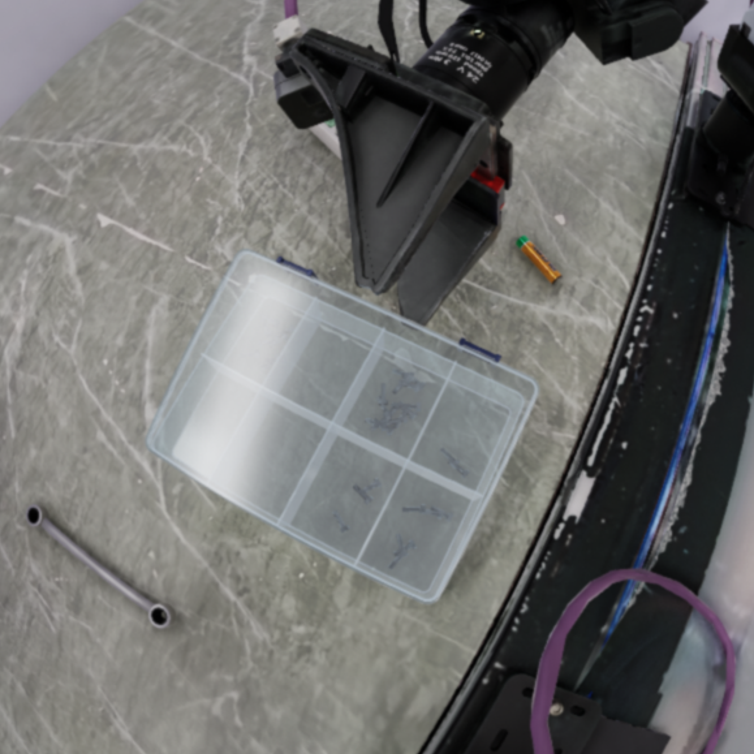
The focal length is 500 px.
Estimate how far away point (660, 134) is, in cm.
42.6
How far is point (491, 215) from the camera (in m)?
0.277
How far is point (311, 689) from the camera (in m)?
0.258
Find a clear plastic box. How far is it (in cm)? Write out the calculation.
Pixel: (331, 409)
Edges: (283, 533), (393, 312)
Size in the image = sqrt((393 - 283)**2 + (533 - 312)**2) = 247 px
Physical size ~ 13.5 cm
Distance from the camera = focal length * physical size / size in the image = 500 * 13.5 / 247 = 27.3 cm
